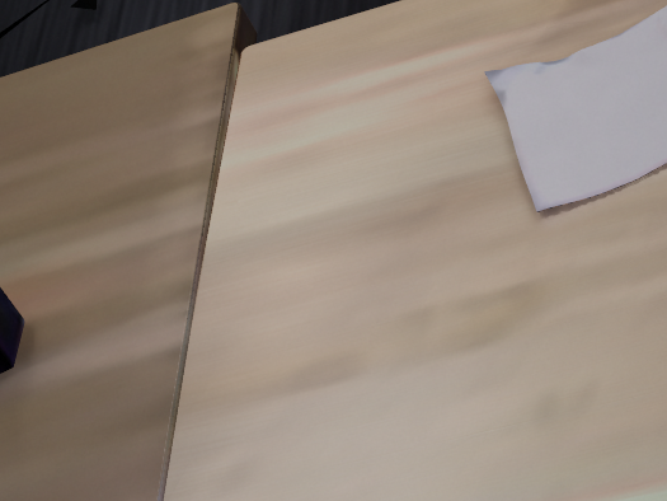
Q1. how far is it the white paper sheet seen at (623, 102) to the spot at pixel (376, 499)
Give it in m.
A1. 0.37 metres.

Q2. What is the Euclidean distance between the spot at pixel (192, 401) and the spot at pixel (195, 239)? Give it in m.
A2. 0.17 metres.

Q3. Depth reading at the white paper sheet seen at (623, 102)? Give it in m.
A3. 1.73 metres.

